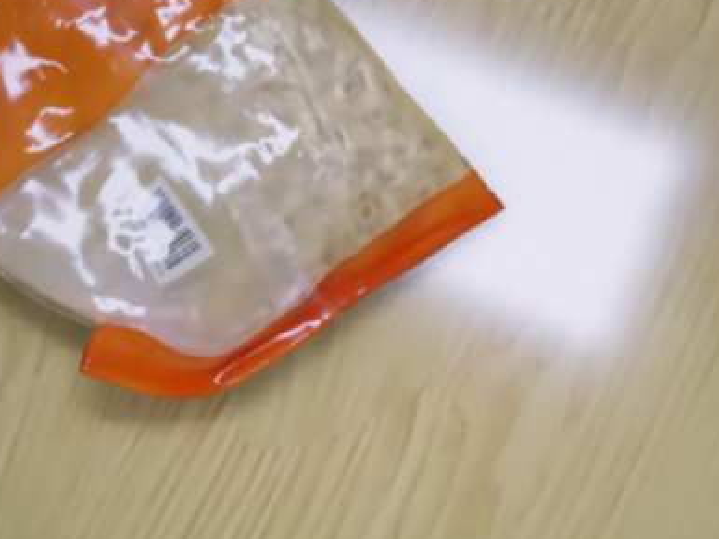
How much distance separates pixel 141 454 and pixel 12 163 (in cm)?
12.4

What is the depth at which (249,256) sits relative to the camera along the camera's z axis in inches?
39.74

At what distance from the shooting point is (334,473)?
1039 millimetres

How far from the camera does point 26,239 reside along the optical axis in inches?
39.45

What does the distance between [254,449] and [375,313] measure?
2.77 inches

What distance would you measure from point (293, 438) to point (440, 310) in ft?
0.25

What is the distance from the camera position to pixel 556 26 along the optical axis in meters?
1.07

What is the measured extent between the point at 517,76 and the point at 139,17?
153 mm

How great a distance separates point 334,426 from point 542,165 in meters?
0.13

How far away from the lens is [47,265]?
1.00m

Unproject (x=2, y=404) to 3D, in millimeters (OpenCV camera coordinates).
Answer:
(-138, 52, 1039)

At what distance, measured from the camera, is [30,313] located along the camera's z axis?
104.4cm

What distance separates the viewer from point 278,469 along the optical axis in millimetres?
1038

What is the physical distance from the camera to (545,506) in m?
1.04

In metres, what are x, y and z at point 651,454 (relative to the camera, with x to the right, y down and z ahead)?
(0.113, 0.072, 1.043)

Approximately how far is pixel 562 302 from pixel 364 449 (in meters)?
0.10

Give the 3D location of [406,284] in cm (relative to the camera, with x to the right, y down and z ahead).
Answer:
(1.8, 0.6, 105.0)

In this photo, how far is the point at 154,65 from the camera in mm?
1017
